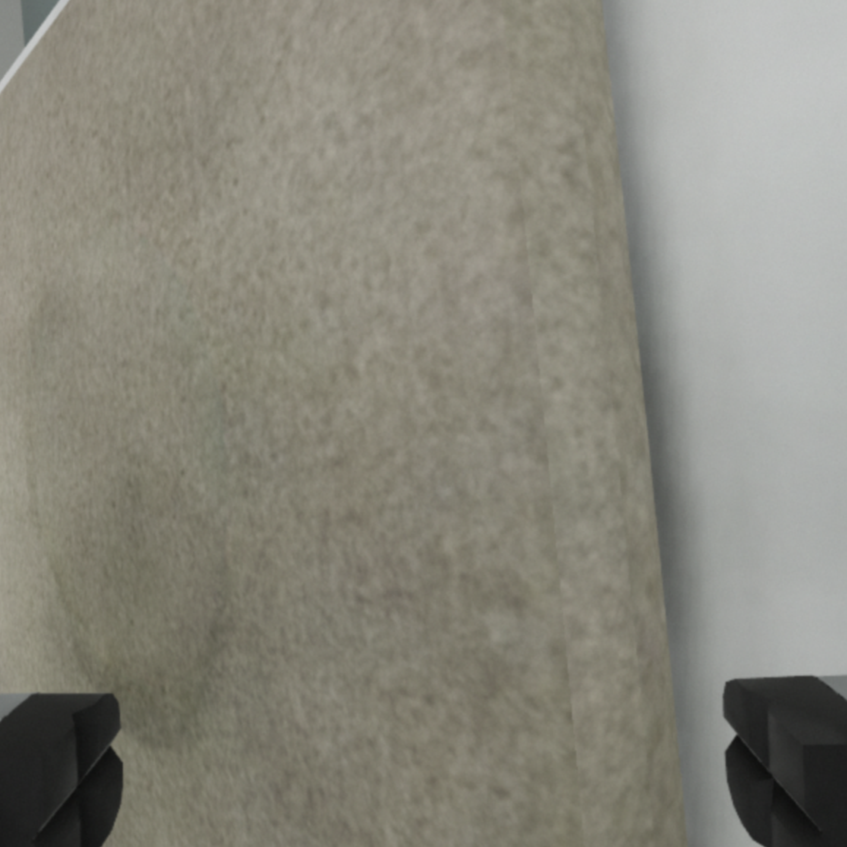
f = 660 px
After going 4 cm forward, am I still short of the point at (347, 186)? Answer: yes
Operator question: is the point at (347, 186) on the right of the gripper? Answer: no
